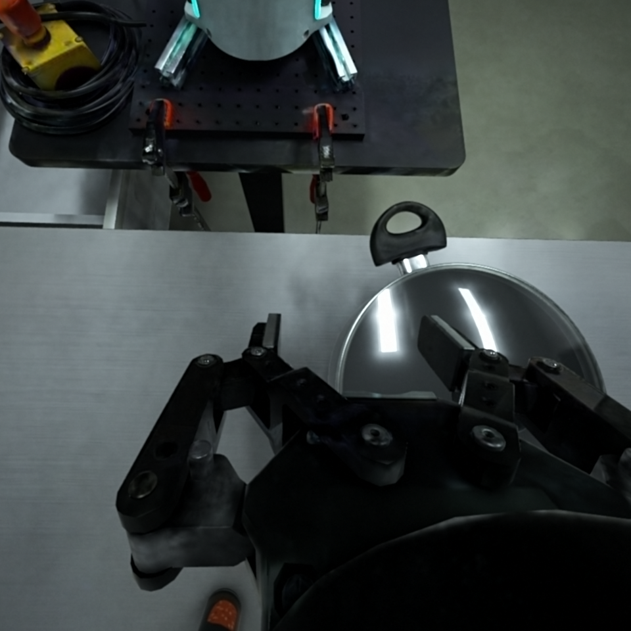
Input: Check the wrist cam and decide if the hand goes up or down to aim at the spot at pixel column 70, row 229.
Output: Up
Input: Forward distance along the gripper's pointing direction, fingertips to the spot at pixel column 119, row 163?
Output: 272 millimeters
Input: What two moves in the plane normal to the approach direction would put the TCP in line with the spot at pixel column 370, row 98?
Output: Right 77 millimeters, up 184 millimeters
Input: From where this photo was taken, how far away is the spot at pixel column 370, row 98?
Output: 408 millimeters
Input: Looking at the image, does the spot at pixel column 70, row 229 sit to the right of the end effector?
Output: No
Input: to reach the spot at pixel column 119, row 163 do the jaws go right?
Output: No
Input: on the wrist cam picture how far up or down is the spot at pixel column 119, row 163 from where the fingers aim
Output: Up 98 millimeters
